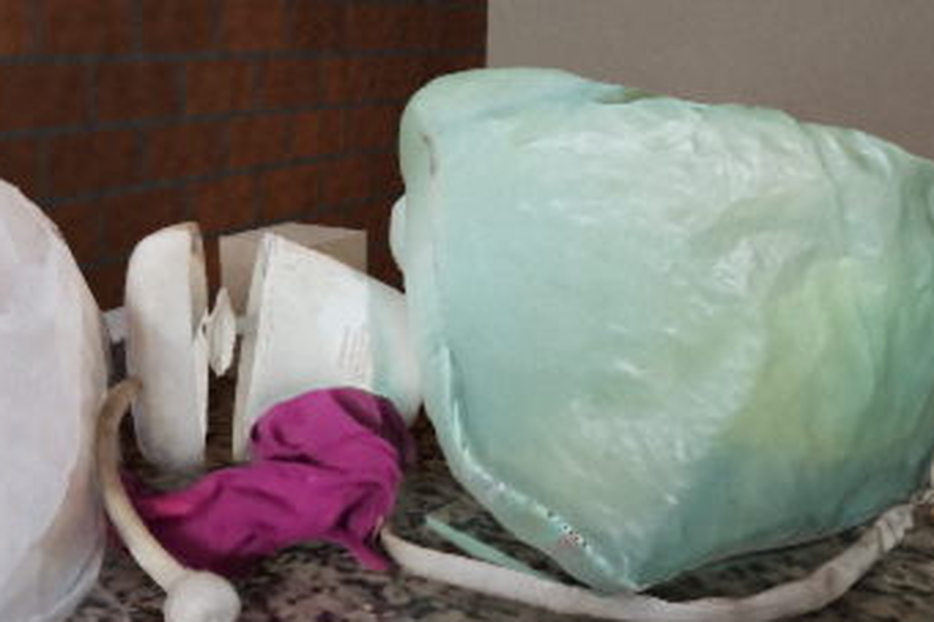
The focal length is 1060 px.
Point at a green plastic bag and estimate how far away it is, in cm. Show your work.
Location: (549, 261)
Edge pixels: (638, 591), (726, 104)
Size in the image = √((726 − 638)² + (591 − 104)²) = 495 px
Physical size ≈ 18.8 cm
Depth = focal length × physical size ÷ size in the image = 1060 × 18.8 ÷ 495 = 40.3 cm
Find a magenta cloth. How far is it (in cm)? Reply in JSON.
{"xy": [360, 458], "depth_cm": 48.5}
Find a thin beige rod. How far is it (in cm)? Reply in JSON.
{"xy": [204, 620], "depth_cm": 37.8}
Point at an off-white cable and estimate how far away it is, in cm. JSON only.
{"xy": [765, 612], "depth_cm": 42.1}
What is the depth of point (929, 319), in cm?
42.4
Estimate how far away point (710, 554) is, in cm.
41.6
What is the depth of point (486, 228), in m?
0.439
